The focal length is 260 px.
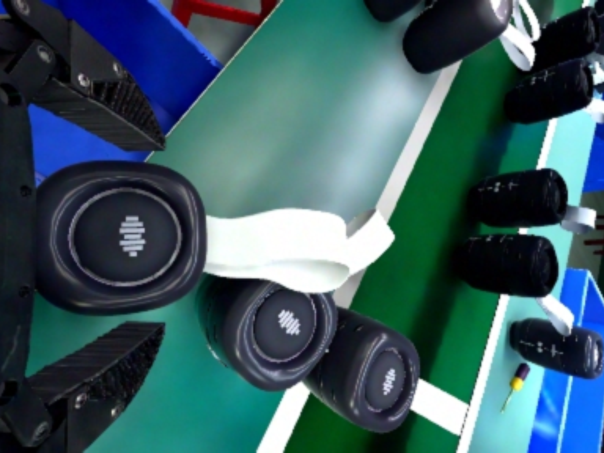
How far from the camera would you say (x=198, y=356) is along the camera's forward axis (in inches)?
12.29

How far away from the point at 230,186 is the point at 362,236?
186mm

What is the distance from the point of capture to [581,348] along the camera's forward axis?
63.3 centimetres

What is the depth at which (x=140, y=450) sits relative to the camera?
0.28 m

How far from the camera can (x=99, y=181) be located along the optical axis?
0.15m

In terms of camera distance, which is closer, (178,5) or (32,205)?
(32,205)

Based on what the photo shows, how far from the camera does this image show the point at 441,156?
24.04 inches

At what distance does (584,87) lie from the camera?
26.86 inches

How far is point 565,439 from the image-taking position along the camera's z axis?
1051 millimetres

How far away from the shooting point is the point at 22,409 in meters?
0.07

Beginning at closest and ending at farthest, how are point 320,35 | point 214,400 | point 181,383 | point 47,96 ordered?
point 47,96
point 181,383
point 214,400
point 320,35

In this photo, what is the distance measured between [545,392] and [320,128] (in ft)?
3.32

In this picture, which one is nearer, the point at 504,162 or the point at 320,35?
the point at 320,35

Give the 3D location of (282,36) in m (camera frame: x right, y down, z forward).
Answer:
(-0.034, -0.283, 0.392)

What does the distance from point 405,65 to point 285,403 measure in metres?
0.64

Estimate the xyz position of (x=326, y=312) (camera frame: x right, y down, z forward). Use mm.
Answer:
(19, 78, 244)

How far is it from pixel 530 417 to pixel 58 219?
114.0 cm

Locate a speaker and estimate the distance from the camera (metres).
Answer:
(123, 266), 0.161 metres
